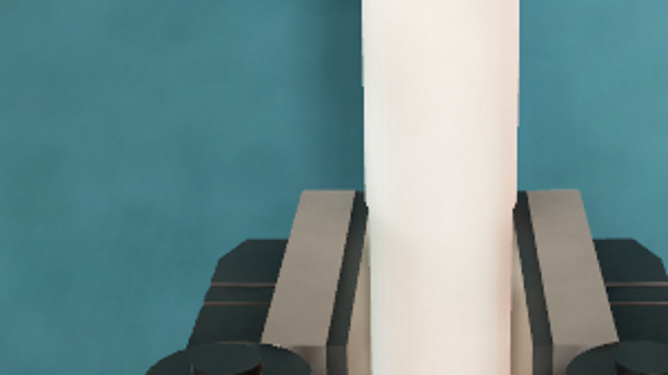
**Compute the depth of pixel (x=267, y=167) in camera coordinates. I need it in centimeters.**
Maybe 22.4 cm.

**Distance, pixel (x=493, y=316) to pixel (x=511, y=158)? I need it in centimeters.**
approx 1.5 cm

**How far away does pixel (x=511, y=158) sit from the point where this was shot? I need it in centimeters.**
14.9 cm.

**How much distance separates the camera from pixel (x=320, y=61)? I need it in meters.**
0.219 m from the camera.

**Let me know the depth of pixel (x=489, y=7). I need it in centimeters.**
Estimated at 14.1 cm.

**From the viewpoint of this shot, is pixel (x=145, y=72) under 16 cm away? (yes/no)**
no

